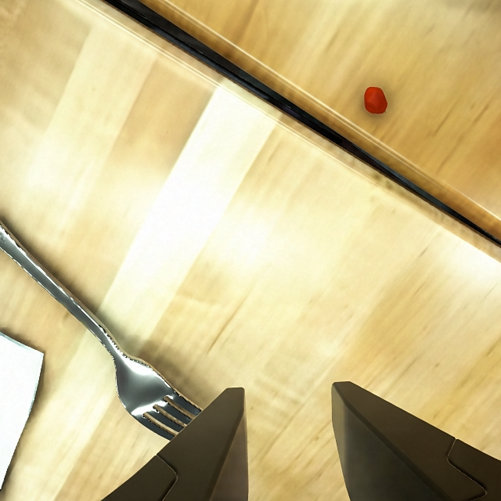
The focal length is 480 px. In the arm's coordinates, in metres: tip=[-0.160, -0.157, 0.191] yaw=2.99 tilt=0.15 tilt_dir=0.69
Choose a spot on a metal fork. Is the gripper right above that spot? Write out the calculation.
Metal fork: pixel (145, 394)
Where the gripper would land: (288, 258)
Offset right in the picture ≈ -0.064 m
Offset up in the picture ≈ -0.055 m
Picture right, in the arm's axes = (cos(yaw), sin(yaw)) = (cos(2.99), sin(2.99)) = (-0.989, 0.151)
Picture up, in the arm's axes = (-sin(yaw), cos(yaw)) = (-0.151, -0.989)
Move = offset right * picture right + offset up * picture up = -0.064 * (-0.989, 0.151) + (-0.055) * (-0.151, -0.989) = (0.072, 0.045) m
New position = tip + move = (-0.160, -0.157) + (0.072, 0.045) = (-0.088, -0.112) m
Length of the move = sqrt(0.072^2 + 0.045^2) = 0.085 m
Lined up (within 0.02 m)? 0.085 >= 0.02, so no
